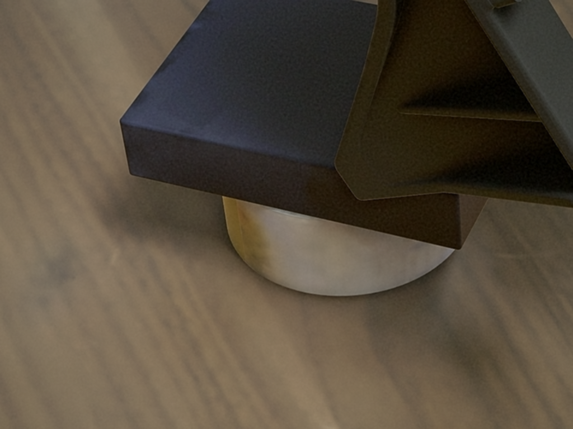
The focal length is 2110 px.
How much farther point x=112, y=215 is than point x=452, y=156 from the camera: 102 millimeters.
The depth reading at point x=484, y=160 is 474 millimeters.
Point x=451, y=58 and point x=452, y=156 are 30 millimeters apart.
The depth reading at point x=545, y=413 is 511 millimeters.
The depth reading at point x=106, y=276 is 562 millimeters.
